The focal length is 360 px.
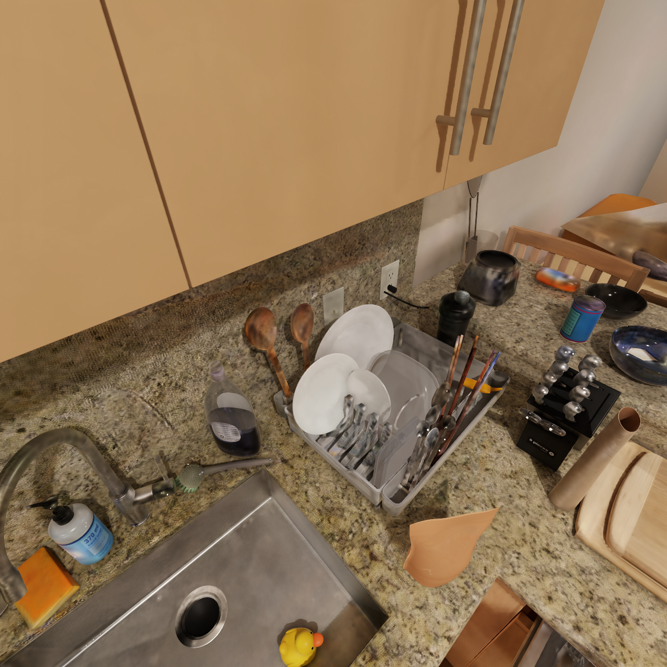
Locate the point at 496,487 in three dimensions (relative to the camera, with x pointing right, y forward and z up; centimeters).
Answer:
(35.7, 79.6, -33.7)

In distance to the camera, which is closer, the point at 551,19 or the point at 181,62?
the point at 181,62

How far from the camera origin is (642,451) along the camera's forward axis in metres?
0.841

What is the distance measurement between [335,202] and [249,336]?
38.9 cm

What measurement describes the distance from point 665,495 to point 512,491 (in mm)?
293

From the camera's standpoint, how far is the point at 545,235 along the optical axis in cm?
133.8

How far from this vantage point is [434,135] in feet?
1.527

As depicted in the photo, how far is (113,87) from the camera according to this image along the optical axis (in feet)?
0.761

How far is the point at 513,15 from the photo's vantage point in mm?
415

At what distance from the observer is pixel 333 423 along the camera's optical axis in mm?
858

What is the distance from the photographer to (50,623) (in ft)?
2.070

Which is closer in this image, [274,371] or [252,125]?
[252,125]

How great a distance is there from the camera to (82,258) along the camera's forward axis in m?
0.263

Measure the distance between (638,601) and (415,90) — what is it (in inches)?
34.89

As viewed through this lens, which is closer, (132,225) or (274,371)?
(132,225)

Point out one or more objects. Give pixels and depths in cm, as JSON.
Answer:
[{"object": "clear bottle", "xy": [241, 428], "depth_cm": 78.7}, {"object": "blue soap bottle", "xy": [66, 524], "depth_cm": 62.6}, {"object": "cardboard paper towel core", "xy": [583, 481], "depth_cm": 67.7}, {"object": "faucet spout", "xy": [11, 585], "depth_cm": 45.3}]

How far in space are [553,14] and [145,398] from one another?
0.911 m

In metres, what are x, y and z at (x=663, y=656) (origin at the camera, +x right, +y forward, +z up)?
(0.522, 0.575, -0.510)
